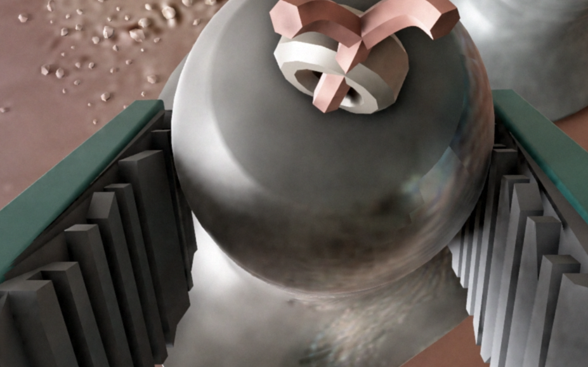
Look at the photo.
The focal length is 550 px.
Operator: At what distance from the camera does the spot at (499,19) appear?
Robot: 15.8 cm
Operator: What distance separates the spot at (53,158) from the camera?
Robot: 18.0 cm
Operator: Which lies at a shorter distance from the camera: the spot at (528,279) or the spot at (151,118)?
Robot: the spot at (528,279)
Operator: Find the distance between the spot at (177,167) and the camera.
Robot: 6.0 cm
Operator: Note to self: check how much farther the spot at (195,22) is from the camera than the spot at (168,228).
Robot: 12.4 cm
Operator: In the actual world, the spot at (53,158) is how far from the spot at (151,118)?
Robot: 12.3 cm
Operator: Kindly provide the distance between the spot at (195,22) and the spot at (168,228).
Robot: 13.9 cm
